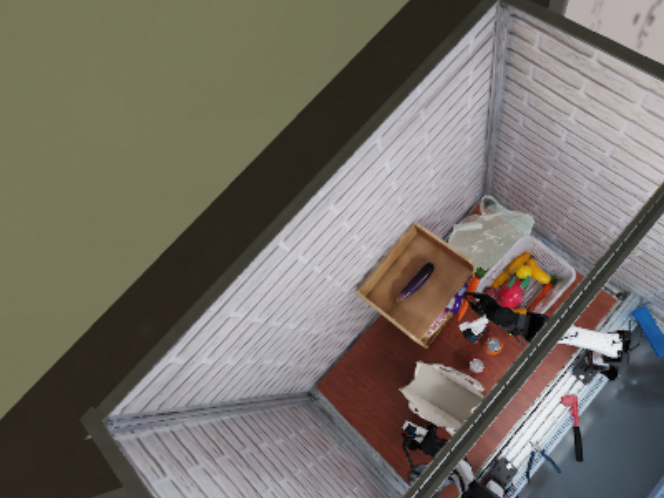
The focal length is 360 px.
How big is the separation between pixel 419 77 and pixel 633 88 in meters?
0.445

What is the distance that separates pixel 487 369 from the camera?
4.420 feet

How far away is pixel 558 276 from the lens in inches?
52.85

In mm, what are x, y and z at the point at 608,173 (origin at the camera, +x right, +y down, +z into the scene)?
(761, -209, 886)

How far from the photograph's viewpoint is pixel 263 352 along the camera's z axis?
1076 millimetres

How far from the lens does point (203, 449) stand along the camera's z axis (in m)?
0.905

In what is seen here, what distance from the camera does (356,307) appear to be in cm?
140.8

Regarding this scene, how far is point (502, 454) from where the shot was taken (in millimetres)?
1235

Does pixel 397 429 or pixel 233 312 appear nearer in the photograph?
pixel 233 312

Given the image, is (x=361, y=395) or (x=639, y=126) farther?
(x=361, y=395)

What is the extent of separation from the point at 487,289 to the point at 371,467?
2.842 ft

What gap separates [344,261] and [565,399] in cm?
99.9

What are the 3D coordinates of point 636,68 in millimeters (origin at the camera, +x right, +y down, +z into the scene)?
(590, -349, 627)

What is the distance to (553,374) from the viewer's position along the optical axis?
4.105 feet

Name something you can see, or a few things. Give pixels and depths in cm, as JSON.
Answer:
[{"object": "small wooden shelf", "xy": [440, 294], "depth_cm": 120.1}, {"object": "white plastic basket", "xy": [561, 279], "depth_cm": 132.0}, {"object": "cream cloth grocery bag", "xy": [444, 392], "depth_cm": 137.7}]

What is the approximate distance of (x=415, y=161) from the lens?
984mm

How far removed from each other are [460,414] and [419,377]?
0.709ft

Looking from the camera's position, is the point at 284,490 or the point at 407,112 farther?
the point at 284,490
